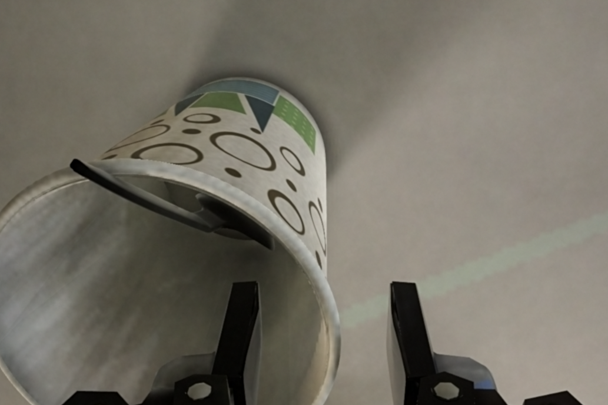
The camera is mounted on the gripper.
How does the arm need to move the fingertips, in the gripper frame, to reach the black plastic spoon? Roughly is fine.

3 cm to the left, 0 cm up and 4 cm forward in the hand's frame.

